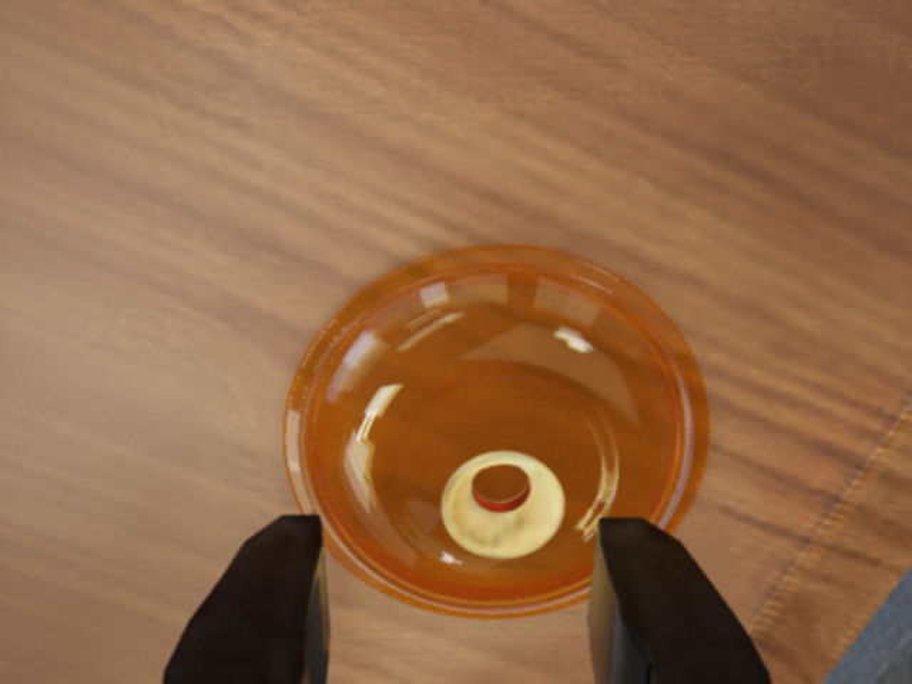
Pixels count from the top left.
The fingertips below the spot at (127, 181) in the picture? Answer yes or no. yes
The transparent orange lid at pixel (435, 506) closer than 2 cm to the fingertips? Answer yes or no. no
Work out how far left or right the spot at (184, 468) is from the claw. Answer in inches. left 2 in
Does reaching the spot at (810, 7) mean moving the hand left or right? right
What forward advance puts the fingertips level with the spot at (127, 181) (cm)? 5 cm
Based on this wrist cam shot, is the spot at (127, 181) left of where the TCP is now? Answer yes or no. yes
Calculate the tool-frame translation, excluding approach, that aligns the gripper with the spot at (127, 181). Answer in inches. left 2 in / up 2 in
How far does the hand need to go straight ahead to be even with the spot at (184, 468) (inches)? 2 in
